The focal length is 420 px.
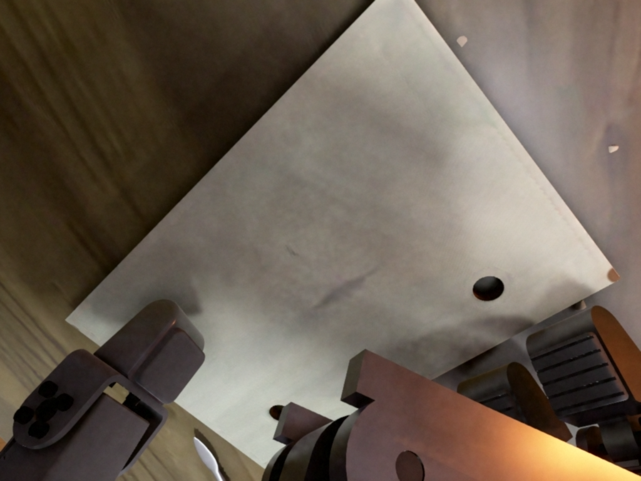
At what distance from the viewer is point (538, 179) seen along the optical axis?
111 mm

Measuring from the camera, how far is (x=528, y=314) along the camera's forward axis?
130 millimetres

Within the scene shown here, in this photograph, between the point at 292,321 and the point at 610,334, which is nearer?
the point at 610,334

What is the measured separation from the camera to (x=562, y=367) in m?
0.116

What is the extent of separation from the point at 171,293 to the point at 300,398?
0.206 feet

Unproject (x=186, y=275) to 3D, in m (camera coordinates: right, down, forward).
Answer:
(-0.045, 0.012, 0.138)

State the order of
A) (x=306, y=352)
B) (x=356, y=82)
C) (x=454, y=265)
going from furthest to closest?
(x=306, y=352)
(x=454, y=265)
(x=356, y=82)

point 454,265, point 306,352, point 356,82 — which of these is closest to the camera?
point 356,82

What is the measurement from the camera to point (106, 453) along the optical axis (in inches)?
4.37

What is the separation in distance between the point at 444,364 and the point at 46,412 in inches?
4.69

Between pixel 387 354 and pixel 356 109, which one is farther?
pixel 387 354

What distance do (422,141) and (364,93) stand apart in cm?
2.0

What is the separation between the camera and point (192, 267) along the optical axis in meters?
0.137

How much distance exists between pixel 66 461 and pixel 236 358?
6.2cm

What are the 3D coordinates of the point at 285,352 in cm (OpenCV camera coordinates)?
(-1.3, 4.0, 14.9)

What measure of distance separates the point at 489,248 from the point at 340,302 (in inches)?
1.92

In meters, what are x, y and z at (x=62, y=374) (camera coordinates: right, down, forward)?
(-0.068, 0.035, 0.109)

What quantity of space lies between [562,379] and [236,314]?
0.102 meters

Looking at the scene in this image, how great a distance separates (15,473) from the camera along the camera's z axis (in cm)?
9.8

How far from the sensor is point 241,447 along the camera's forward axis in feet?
0.580

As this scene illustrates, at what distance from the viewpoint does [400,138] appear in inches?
4.33

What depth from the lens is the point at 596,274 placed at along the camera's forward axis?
0.122 metres
